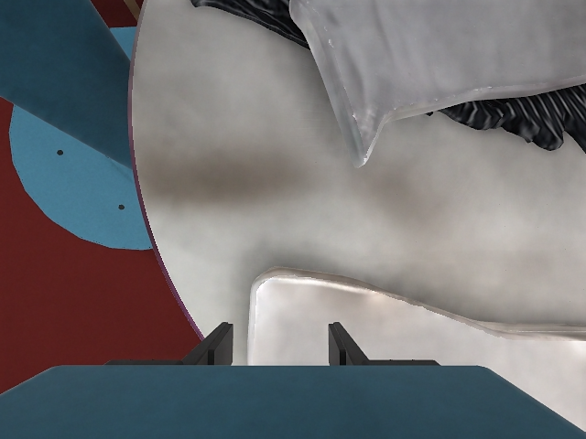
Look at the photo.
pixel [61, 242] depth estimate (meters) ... 0.905
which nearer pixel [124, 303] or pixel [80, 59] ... pixel [80, 59]
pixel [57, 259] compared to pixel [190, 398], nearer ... pixel [190, 398]
